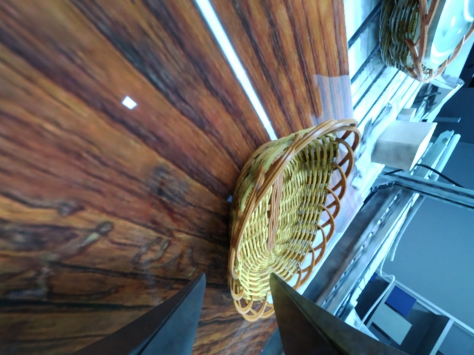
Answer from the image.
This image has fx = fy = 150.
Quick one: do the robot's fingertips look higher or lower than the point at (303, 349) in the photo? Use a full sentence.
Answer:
In the photo, the robot's fingertips appear higher than the point at (303, 349).
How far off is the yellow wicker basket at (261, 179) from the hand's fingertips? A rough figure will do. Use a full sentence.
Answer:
The separation between the fingertips and the yellow wicker basket at (261, 179) measures 7 cm.
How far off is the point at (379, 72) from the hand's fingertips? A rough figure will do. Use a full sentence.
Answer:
The separation between the fingertips and the point at (379, 72) measures 32 cm.
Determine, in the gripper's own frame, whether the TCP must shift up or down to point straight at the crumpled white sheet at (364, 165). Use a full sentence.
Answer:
In the tool frame, pointing straight at the crumpled white sheet at (364, 165) requires the gripper to move up.
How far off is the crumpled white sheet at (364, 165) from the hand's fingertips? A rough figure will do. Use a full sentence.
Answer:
The separation between the fingertips and the crumpled white sheet at (364, 165) measures 29 cm.
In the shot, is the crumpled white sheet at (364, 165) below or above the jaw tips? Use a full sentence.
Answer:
In the shot, the crumpled white sheet at (364, 165) is above the jaw tips.
